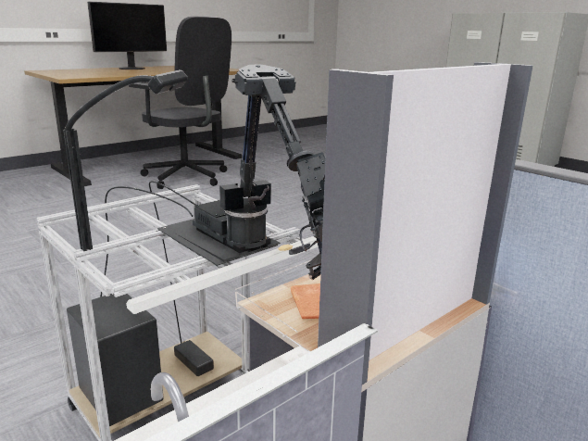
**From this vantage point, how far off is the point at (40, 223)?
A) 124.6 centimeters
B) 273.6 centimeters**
A)

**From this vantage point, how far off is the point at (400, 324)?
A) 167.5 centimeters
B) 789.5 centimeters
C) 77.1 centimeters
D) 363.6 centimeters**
C)

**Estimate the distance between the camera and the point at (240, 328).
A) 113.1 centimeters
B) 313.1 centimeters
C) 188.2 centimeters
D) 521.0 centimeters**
C)

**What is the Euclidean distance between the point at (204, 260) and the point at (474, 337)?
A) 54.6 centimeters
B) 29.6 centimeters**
A)

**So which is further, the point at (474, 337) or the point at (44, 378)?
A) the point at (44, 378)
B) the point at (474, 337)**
A)

